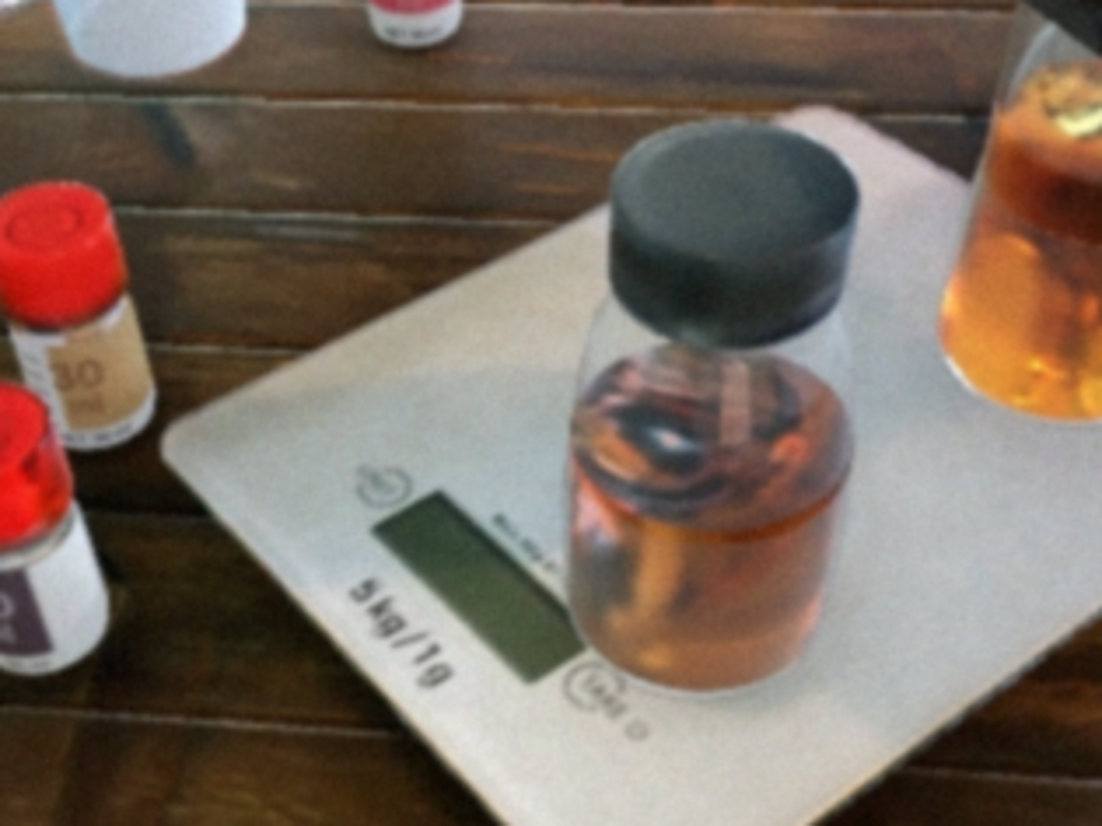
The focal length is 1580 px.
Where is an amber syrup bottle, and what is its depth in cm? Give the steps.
Location: (711, 509)
Edges: (563, 489), (849, 511)
Apparent size = sqrt((849 - 563)**2 + (511 - 489)**2) = 287 px
True size ~ 4.3 cm
Depth = focal length * true size / apparent size = 1580 * 4.3 / 287 = 23.7 cm
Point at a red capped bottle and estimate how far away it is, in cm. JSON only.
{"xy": [29, 621], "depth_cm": 28.0}
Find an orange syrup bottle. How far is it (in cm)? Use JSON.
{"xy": [1047, 264], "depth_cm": 26.1}
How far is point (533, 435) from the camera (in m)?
0.305
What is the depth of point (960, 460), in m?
0.295
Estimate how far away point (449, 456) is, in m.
0.302
